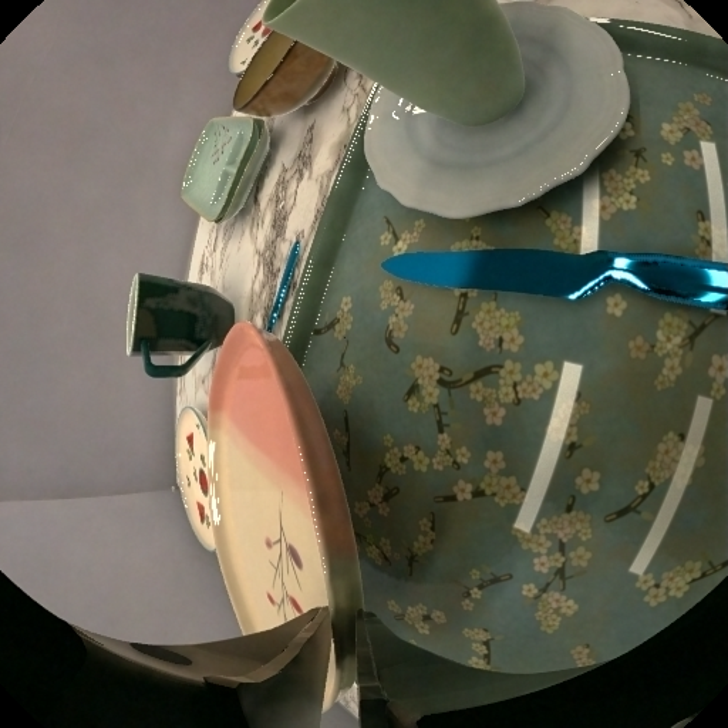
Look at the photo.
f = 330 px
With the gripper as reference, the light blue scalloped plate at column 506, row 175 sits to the right.
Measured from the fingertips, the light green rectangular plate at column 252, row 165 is 36.9 cm away.
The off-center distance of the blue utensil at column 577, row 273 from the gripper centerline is 8.9 cm to the right.
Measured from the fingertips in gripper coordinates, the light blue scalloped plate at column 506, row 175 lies 6.4 cm to the right, 13.9 cm up and 5.4 cm forward.
